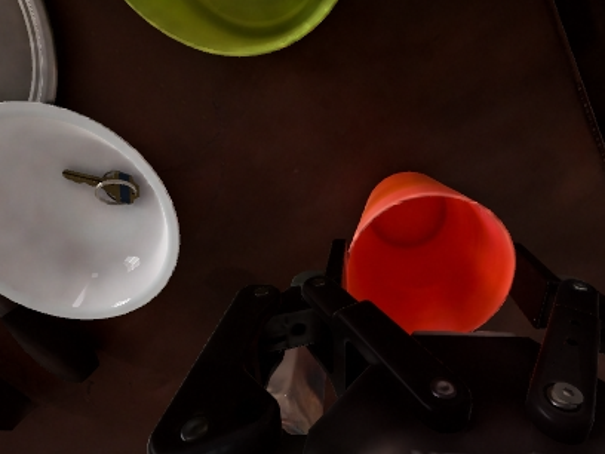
Distance (the brass key seen at 123,192, the white bowl seen at 18,156) (cm):
6
nearer of the brass key seen at 123,192 and the point at 450,150:
point at 450,150
the white bowl seen at 18,156 distance to camera (cm):
24
viewer distance to the point at 36,109 (cm):
20
the point at 516,40 distance from lens (cm):
18
d(the point at 36,109, the point at 450,150) (cm):
24
range the point at 583,28 to the point at 516,40 (cm):
11
